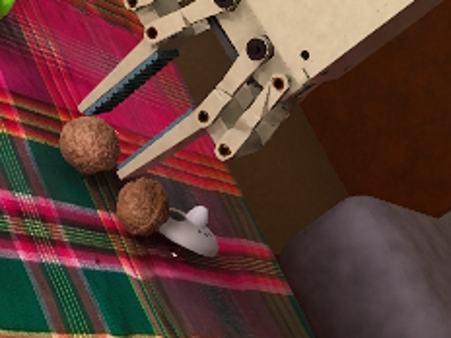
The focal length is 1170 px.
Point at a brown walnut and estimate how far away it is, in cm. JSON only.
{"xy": [92, 154], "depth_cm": 61.4}
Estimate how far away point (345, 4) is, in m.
0.498
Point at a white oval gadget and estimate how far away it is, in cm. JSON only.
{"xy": [189, 232], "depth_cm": 64.2}
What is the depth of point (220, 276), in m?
0.694
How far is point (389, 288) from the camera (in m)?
1.812
